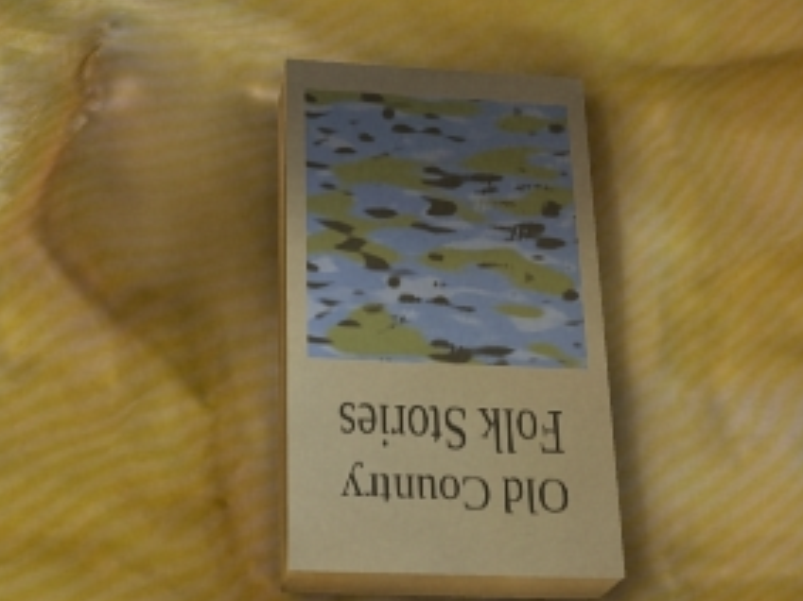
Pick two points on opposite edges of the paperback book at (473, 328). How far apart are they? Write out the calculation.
True size ≈ 11.8 cm
Opposite edges: (278, 328), (603, 328)
Size in pixels = 603 - 278 = 325 px
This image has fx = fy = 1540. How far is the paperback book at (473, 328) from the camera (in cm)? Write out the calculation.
Depth = focal length * true size / size in pixels = 1540 * 11.8 / 325 = 55.9 cm
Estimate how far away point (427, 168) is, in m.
0.57
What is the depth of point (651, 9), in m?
0.61
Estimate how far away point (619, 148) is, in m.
0.61
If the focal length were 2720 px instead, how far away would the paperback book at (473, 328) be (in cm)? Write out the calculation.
Depth = focal length * true size / size in pixels = 2720 * 11.8 / 325 = 98.8 cm
